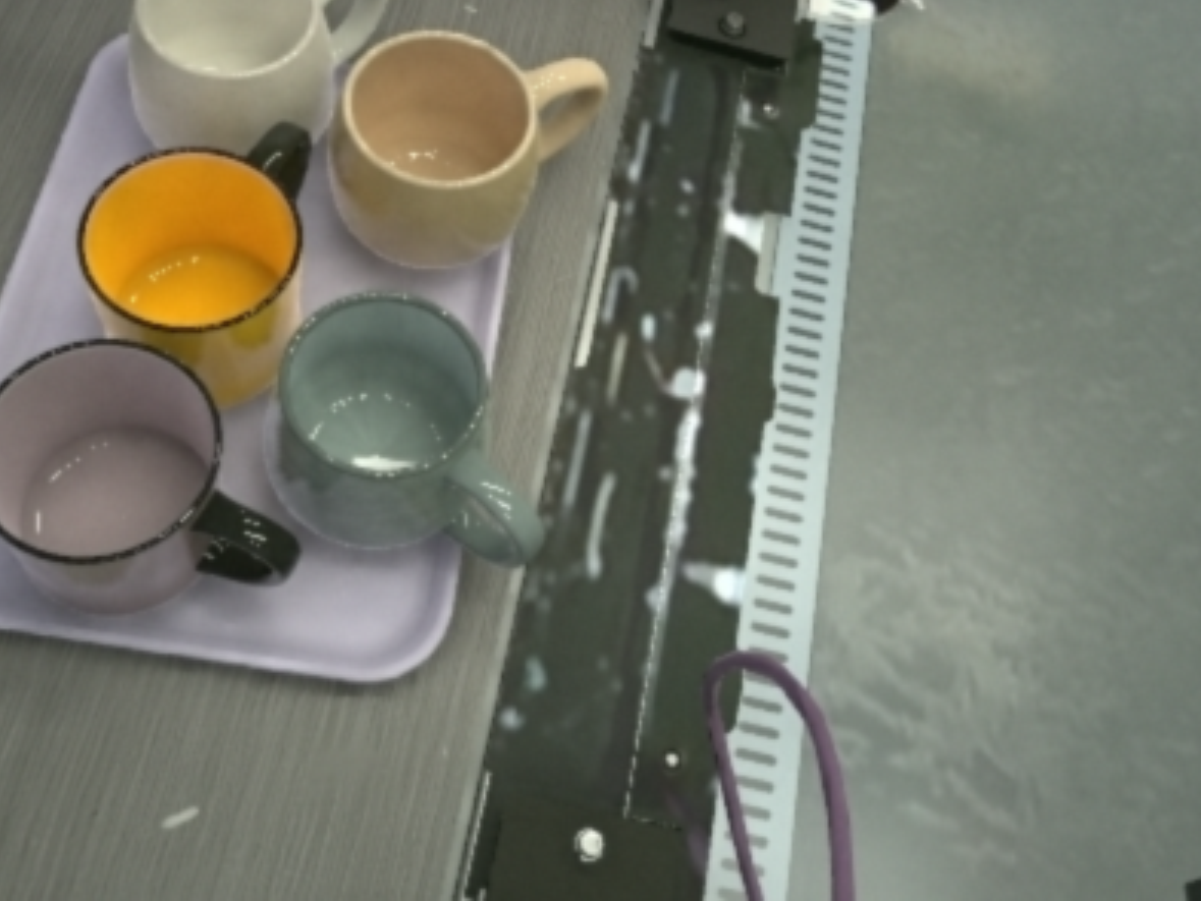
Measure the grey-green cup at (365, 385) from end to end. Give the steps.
Real size ≈ 10.4 cm
Opposite edges: (335, 299), (419, 540)
Size in pixels = √((419 - 335)² + (540 - 299)²) = 255 px
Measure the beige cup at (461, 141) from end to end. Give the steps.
Real size ≈ 10.6 cm
Opposite edges: (435, 268), (482, 40)
Size in pixels = √((482 - 435)² + (268 - 40)²) = 233 px
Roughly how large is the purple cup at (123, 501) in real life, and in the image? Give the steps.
Real size ≈ 11.1 cm
Opposite edges: (36, 355), (179, 594)
Size in pixels = √((179 - 36)² + (594 - 355)²) = 279 px
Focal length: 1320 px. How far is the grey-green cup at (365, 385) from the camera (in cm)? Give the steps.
Depth = focal length × real size / size in pixels = 1320 × 10.4 / 255 = 53.8 cm
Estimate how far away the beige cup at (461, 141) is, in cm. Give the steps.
Depth = focal length × real size / size in pixels = 1320 × 10.6 / 233 = 60.1 cm
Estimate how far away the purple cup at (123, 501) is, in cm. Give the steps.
Depth = focal length × real size / size in pixels = 1320 × 11.1 / 279 = 52.5 cm
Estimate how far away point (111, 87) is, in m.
0.651
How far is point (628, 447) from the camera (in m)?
0.614
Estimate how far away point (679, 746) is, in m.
0.548
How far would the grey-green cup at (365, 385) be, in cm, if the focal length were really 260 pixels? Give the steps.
Depth = focal length × real size / size in pixels = 260 × 10.4 / 255 = 10.6 cm
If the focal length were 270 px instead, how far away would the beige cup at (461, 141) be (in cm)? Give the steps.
Depth = focal length × real size / size in pixels = 270 × 10.6 / 233 = 12.3 cm
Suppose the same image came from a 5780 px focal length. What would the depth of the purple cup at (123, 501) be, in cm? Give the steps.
Depth = focal length × real size / size in pixels = 5780 × 11.1 / 279 = 230.0 cm
